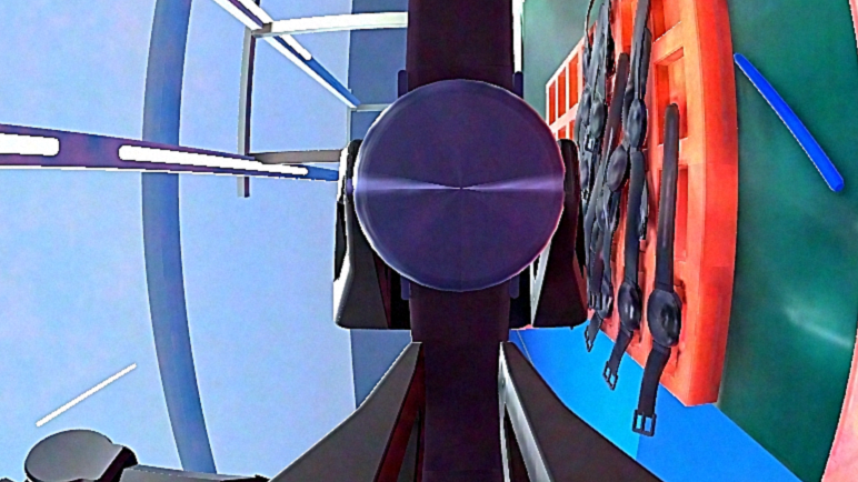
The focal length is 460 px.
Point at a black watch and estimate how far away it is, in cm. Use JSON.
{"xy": [460, 255], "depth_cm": 9.8}
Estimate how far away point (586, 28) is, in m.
0.457
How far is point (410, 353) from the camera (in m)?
0.096
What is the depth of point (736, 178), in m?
0.262
